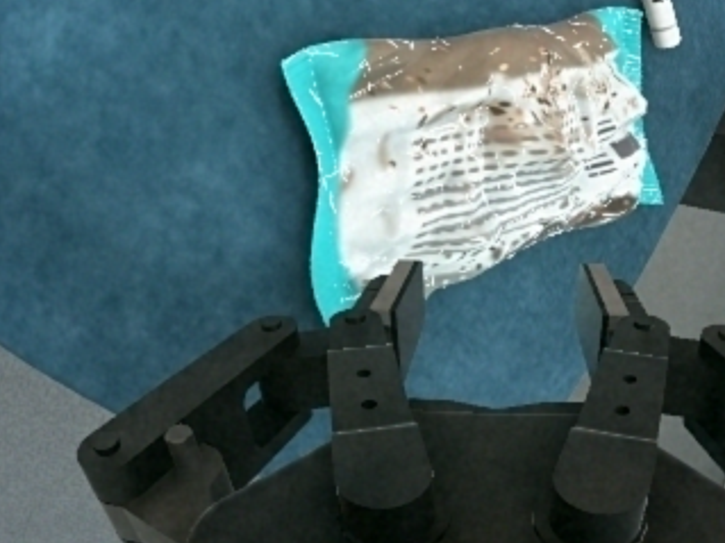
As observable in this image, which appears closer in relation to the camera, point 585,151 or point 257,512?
point 257,512

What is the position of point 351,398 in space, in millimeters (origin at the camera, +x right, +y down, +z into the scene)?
(-2, 20, 81)

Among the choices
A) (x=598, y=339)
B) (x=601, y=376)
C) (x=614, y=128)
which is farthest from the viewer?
(x=614, y=128)

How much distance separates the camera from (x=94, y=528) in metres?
0.956

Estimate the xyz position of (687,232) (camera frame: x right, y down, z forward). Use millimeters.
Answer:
(1173, -125, 1629)

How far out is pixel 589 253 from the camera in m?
0.328

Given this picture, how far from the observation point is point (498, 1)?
0.245m

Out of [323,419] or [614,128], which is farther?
[323,419]

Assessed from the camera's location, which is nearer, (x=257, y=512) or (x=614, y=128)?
(x=257, y=512)

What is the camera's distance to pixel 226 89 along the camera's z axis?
0.670 ft

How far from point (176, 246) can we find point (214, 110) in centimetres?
5.8

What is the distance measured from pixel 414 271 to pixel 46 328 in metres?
0.162

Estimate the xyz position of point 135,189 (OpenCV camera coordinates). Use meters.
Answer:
(-0.095, -0.030, 0.200)

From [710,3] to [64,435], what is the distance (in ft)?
3.884

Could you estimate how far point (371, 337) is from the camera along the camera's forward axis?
0.109m

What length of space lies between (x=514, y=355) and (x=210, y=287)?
0.194m

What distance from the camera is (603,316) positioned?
10.9 centimetres

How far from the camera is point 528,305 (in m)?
0.313

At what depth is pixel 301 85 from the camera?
199 millimetres

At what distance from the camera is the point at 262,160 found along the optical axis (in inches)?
8.66

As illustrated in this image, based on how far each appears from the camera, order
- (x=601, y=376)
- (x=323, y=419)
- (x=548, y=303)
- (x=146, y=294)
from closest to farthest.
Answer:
(x=601, y=376), (x=146, y=294), (x=323, y=419), (x=548, y=303)

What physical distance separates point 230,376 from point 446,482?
1.87 inches

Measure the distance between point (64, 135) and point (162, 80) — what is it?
0.149ft
